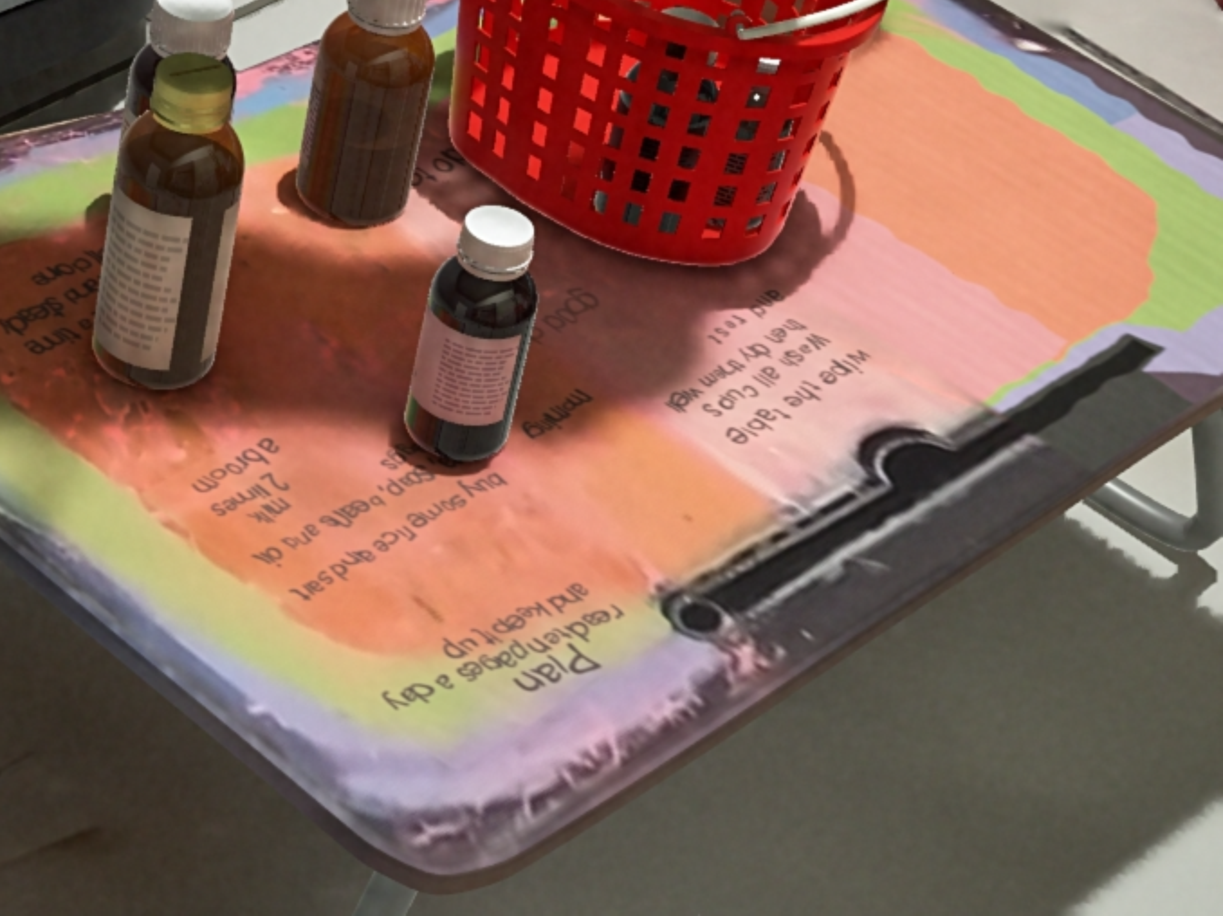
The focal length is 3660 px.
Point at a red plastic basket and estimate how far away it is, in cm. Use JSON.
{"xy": [522, 132], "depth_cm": 155.4}
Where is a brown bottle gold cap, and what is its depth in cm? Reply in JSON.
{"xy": [159, 215], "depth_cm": 137.8}
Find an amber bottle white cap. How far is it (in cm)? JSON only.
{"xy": [349, 184], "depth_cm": 152.9}
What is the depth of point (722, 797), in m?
1.705
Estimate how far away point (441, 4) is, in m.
1.699
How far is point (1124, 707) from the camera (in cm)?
181.2
